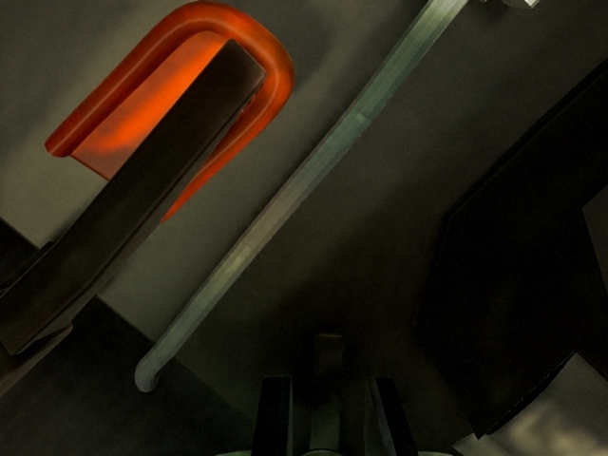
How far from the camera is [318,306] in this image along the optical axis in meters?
0.166

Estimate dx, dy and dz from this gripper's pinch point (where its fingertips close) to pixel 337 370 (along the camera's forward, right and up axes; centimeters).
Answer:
(0.6, 0.3, 0.8)

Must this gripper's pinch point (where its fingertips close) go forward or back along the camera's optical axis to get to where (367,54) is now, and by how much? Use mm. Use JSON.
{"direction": "back", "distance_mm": 18}

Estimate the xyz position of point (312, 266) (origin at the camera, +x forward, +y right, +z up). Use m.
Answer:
(0.162, 0.002, -0.010)

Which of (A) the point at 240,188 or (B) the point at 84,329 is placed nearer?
(A) the point at 240,188

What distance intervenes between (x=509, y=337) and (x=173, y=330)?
0.273ft

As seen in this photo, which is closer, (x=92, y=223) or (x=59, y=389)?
(x=92, y=223)

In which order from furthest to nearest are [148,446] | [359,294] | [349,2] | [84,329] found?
[148,446]
[84,329]
[359,294]
[349,2]

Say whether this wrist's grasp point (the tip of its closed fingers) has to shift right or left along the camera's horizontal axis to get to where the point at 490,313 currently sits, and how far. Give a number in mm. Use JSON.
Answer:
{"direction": "right", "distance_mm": 40}

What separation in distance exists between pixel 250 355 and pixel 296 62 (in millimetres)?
76

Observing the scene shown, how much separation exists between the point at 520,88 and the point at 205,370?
0.345 ft

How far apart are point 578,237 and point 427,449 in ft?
0.235

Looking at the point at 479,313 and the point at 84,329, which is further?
the point at 84,329

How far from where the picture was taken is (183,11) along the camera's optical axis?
12.0 cm

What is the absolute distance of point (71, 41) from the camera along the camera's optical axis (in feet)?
0.472

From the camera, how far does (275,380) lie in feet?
0.504

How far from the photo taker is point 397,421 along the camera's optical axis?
0.141m

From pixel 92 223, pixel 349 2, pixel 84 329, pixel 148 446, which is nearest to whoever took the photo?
pixel 92 223

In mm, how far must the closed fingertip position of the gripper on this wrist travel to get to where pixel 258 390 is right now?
21

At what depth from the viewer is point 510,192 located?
0.494 ft

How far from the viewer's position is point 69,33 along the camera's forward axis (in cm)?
14.3

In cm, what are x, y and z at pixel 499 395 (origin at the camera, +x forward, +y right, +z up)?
(16.9, 5.1, -4.4)

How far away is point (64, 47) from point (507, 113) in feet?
0.332

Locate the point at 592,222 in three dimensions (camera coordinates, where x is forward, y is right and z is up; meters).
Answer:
(0.158, 0.070, 0.001)

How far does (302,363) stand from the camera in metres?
0.171

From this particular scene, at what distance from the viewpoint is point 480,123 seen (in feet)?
0.493

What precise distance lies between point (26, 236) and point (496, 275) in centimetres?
11.5
